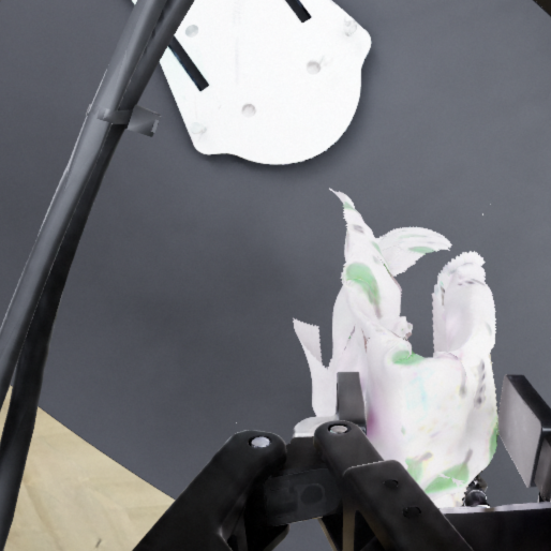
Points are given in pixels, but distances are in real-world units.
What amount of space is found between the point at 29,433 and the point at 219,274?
44.1 centimetres

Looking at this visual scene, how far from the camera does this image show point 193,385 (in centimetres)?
54.3

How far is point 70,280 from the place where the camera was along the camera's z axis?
534mm

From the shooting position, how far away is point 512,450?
0.454ft

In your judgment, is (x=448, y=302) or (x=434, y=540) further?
(x=448, y=302)

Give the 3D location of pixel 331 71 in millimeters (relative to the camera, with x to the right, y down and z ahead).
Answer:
(45, -188, 443)

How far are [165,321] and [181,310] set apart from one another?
22 millimetres

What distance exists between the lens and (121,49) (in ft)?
0.23

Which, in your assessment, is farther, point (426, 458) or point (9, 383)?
point (426, 458)

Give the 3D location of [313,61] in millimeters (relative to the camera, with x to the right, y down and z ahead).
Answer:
(29, -197, 443)

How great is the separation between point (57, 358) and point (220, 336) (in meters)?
0.20

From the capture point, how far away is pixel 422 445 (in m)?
0.14

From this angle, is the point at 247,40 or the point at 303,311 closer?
the point at 247,40

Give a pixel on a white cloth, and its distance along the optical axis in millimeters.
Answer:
(425, 436), 135 millimeters

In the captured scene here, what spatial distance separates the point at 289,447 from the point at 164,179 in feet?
1.38

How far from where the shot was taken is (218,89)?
45.8 centimetres

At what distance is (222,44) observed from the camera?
448mm

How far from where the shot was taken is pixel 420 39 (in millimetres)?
445
